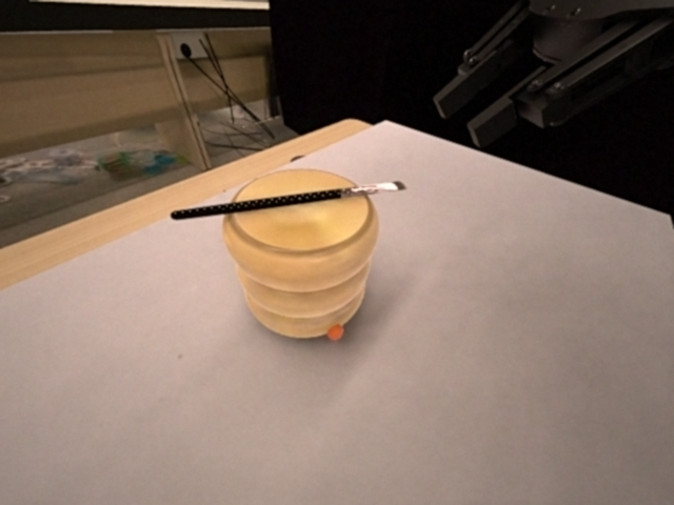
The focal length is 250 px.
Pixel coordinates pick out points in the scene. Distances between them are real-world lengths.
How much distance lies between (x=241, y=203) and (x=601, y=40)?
182 millimetres

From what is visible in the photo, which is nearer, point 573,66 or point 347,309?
point 573,66

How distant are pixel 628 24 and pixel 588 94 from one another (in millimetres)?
24

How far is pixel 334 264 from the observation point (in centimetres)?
13.4

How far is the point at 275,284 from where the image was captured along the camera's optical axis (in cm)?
13.8

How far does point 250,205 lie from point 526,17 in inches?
7.40

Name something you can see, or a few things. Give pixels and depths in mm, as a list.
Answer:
- black makeup brush (308, 199): 155 mm
- cream ribbed cup (303, 276): 131 mm

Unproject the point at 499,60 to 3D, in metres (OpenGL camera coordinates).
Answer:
(0.095, 0.112, -0.143)

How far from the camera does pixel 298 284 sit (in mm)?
135

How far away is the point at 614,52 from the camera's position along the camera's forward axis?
9.8 centimetres

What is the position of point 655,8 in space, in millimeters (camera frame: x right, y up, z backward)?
(118, 90, -91)

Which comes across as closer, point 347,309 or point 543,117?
point 543,117

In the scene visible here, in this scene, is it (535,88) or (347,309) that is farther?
(347,309)

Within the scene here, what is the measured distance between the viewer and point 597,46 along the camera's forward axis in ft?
0.34

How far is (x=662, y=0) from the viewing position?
0.296 feet

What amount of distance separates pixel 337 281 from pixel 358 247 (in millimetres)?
23

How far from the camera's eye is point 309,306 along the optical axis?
6.13 inches

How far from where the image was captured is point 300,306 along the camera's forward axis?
155 millimetres
